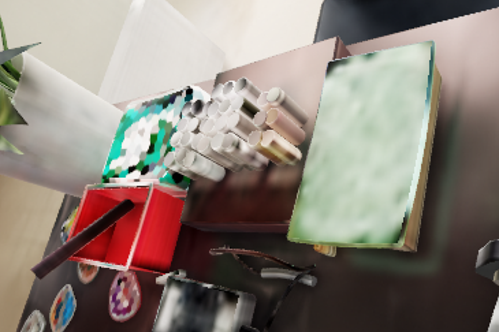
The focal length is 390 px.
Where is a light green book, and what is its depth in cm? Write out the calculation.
Position in the image: (346, 176)
Opposite edges: (313, 133), (431, 151)
Size in pixels = sqrt((431 - 313)^2 + (151 - 133)^2) = 119 px
Actual size ≈ 9.2 cm
Depth = focal length * actual size / size in pixels = 390 * 9.2 / 119 = 30.2 cm
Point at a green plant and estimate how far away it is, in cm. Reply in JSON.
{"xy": [30, 129], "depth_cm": 47.4}
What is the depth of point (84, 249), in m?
0.491
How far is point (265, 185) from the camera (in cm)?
34.6
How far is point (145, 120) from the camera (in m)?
0.467
